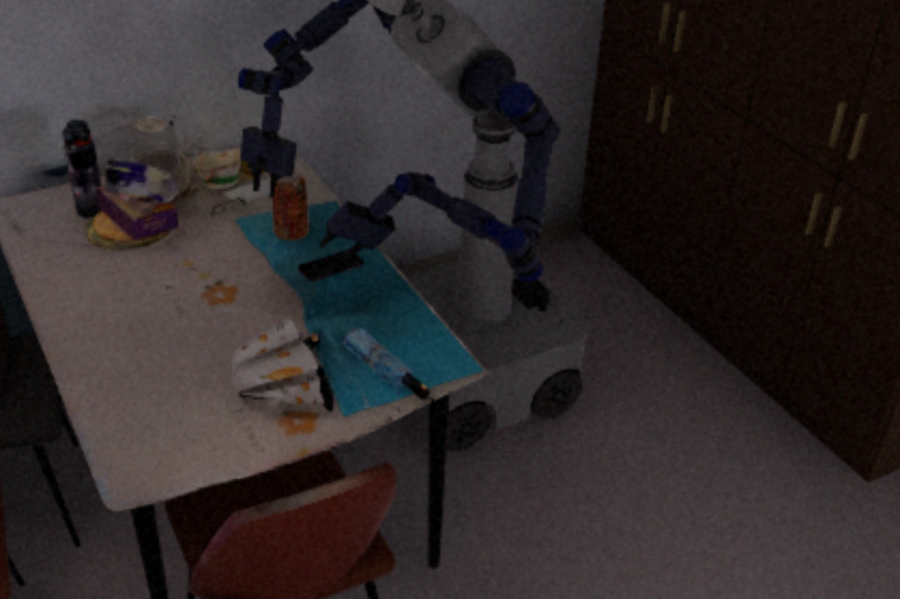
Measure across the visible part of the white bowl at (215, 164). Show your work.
Physical size ~ 12.4 cm
Edge pixels: (196, 168), (238, 168)
Size in the image = 238 - 196 = 42 px
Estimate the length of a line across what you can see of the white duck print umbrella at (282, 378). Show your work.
Physical size ~ 21.1 cm
Edge pixels: (282, 322), (282, 411)
Size in the image = 411 - 322 = 89 px
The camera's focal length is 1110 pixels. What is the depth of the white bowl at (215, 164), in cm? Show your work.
Depth = focal length * physical size / size in the image = 1110 * 12.4 / 42 = 327.7 cm
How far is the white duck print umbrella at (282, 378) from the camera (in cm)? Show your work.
Depth = focal length * physical size / size in the image = 1110 * 21.1 / 89 = 263.2 cm
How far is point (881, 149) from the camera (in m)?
3.055
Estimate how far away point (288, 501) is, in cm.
218.3
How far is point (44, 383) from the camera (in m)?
3.037
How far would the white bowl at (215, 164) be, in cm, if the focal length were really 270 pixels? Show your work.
Depth = focal length * physical size / size in the image = 270 * 12.4 / 42 = 79.7 cm
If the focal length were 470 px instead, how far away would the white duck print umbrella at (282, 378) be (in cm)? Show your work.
Depth = focal length * physical size / size in the image = 470 * 21.1 / 89 = 111.4 cm
